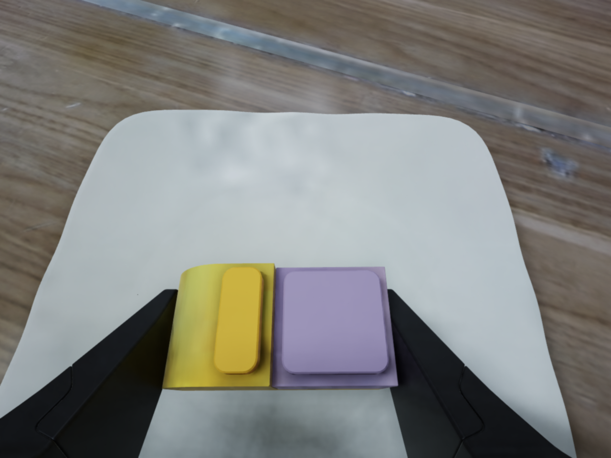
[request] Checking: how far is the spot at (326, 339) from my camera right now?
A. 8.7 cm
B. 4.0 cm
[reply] A
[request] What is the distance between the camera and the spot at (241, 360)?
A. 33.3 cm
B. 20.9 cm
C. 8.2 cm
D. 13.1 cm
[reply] C
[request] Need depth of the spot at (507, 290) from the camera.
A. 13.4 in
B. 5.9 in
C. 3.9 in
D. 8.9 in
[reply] B
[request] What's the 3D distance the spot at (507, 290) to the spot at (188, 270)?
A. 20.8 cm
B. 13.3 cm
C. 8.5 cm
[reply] B
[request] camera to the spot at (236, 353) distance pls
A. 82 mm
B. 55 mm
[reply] A
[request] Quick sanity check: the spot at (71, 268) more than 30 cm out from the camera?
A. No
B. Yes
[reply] A
